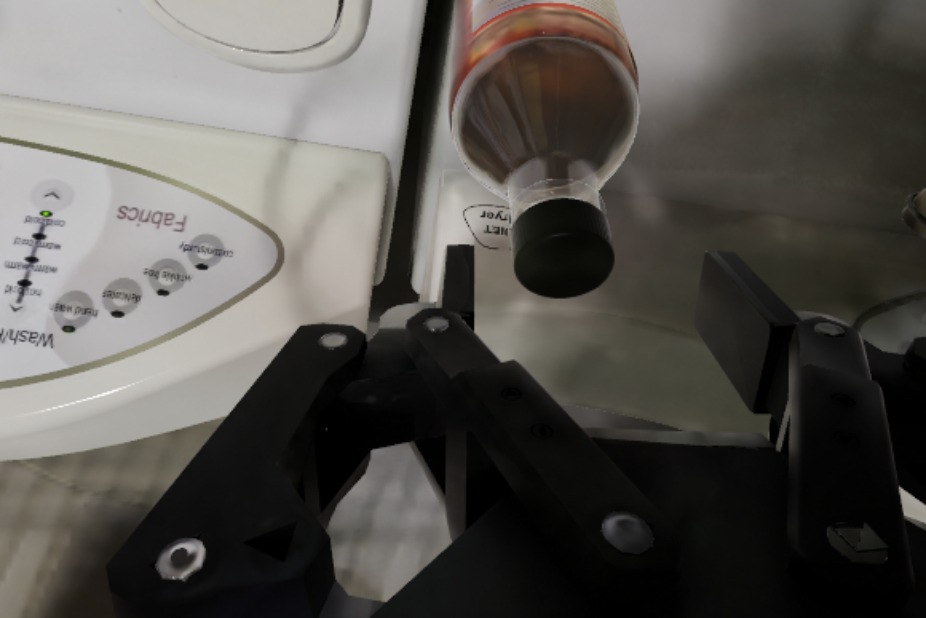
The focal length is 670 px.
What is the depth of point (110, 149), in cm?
36.7
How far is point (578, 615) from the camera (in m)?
0.071
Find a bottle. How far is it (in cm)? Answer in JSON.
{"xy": [518, 126], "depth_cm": 21.2}
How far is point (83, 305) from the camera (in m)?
0.340
